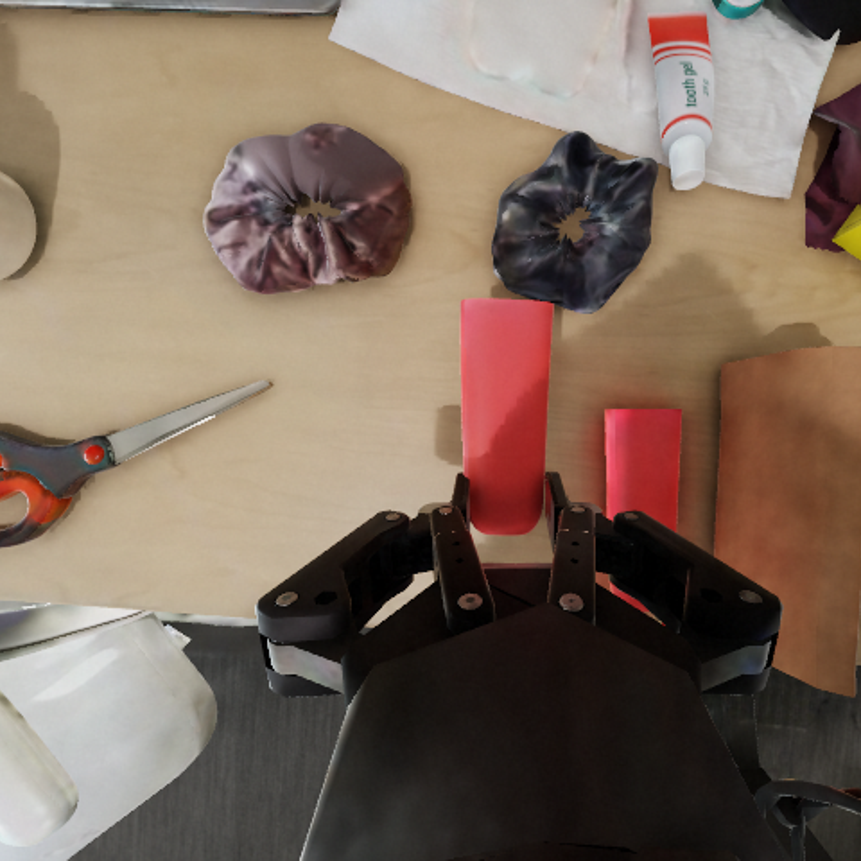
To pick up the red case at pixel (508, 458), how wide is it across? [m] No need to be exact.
Roughly 0.04 metres.
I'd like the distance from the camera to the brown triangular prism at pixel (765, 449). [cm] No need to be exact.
23 centimetres or so.
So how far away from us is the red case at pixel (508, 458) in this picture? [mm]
It's 193 millimetres away.
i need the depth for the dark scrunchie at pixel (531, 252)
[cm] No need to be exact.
Maybe 24 centimetres.
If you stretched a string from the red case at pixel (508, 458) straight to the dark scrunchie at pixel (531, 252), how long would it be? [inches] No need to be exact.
Best guess: 5 inches.
